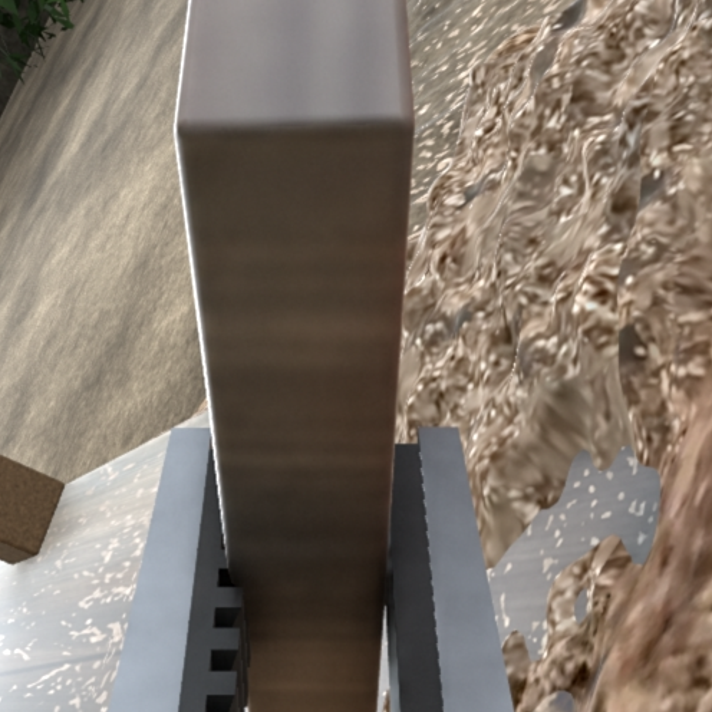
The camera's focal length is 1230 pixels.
Q1. Compute the depth of the surface at (582, 124) in camera coordinates.
[A] 49.5 centimetres
[B] 24.5 centimetres
A1. A

Q2. Of the two, the surface at (577, 567) and the brown wooden shingle @ (297, 82), which one is farther back?
[A] the brown wooden shingle @ (297, 82)
[B] the surface at (577, 567)
A2. B

Q3. Find the depth of the surface at (404, 39).
[A] 3.1 centimetres
[B] 6.7 centimetres
A3. B

Q4. Of the surface at (224, 659) and the surface at (696, 116), which lies nearer to the camera?
[A] the surface at (224, 659)
[B] the surface at (696, 116)
A4. A

Q5. Of the two, the surface at (263, 9) and the surface at (583, 465), which one is farther back?
[A] the surface at (583, 465)
[B] the surface at (263, 9)
A5. A

Q6. What distance separates the brown wooden shingle @ (297, 82) from the surface at (404, 39), in centimeters?
A6. 0.7 centimetres

